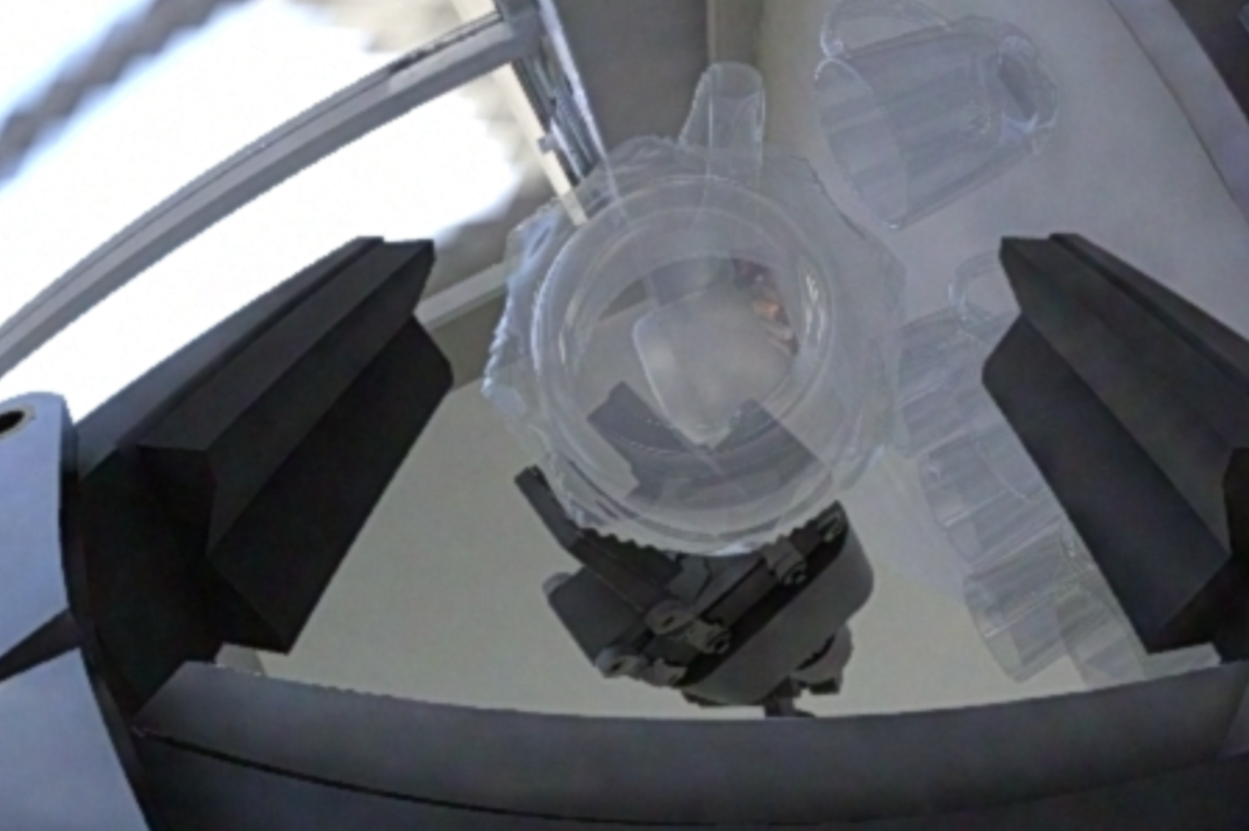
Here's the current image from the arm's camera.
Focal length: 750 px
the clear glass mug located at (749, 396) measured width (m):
0.060
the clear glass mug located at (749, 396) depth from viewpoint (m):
0.102
